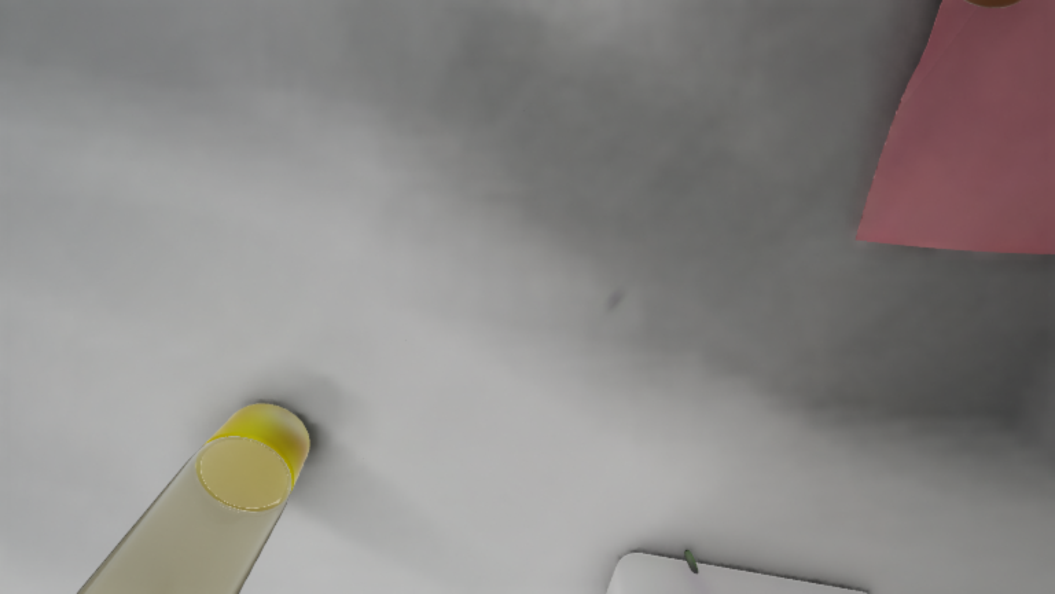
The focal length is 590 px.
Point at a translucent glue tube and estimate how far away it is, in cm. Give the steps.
Location: (234, 503)
Edges: (165, 486), (255, 562)
Size in the image = sqrt((255 - 165)**2 + (562 - 486)**2) = 118 px
Physical size ~ 2.4 cm
Distance from the camera = focal length * physical size / size in the image = 590 * 2.4 / 118 = 12.0 cm
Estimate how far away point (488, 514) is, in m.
0.164
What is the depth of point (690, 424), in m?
0.153
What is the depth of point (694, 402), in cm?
15.0
